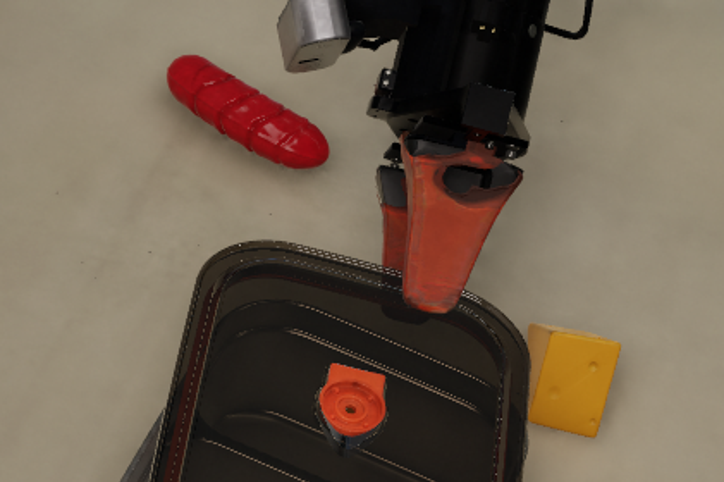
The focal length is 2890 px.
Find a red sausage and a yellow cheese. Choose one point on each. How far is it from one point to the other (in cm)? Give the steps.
Red sausage: at (262, 131), depth ≈ 146.1 cm
Yellow cheese: at (566, 383), depth ≈ 138.0 cm
Gap across the image ≈ 19.5 cm
Depth gap = 146.1 - 138.0 = 8.1 cm
Distance = √(gap across the image² + depth gap²) = √(19.5² + 8.1²) = 21.1 cm
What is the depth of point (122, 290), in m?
1.381
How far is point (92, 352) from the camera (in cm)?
134.5
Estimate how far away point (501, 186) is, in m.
1.268
